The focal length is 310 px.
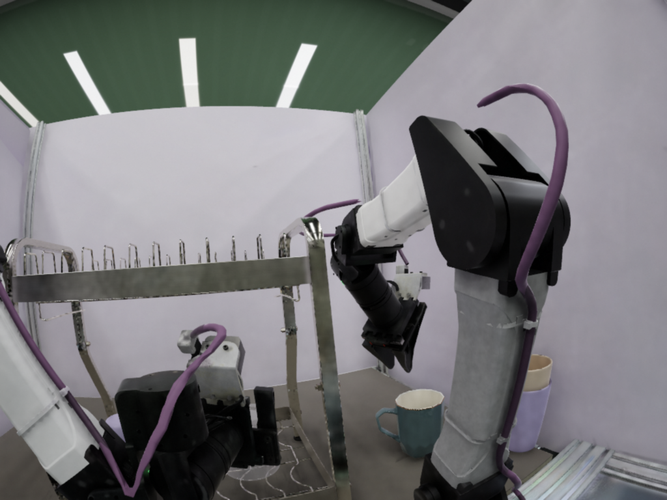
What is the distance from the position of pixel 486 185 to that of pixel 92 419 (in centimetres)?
34.5

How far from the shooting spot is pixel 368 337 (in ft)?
1.597

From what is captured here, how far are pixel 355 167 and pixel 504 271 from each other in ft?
3.176

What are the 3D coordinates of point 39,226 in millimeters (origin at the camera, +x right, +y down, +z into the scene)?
(-974, -77, 680)

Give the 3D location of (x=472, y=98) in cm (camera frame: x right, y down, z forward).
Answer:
(31.3, -34.1, 58.3)

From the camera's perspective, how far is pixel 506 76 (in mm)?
478

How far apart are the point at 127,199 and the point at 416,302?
88.2 cm

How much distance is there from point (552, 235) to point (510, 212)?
0.051 m

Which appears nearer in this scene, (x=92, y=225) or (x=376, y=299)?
(x=376, y=299)

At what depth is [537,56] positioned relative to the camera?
15.60 inches

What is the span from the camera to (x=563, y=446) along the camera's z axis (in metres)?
0.370

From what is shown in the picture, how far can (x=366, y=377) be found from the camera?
0.899 m

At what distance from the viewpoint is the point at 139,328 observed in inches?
31.09

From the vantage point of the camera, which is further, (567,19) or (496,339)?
(567,19)

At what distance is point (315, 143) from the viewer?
40.80 inches

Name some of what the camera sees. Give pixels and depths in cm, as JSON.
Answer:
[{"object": "silver metal dish rack", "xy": [184, 284], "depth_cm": 27.9}, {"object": "blue green cup", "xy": [421, 424], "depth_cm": 42.9}]

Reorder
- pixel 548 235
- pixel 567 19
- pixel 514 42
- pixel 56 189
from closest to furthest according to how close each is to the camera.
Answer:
pixel 548 235 < pixel 567 19 < pixel 514 42 < pixel 56 189

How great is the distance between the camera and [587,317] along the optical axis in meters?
0.368
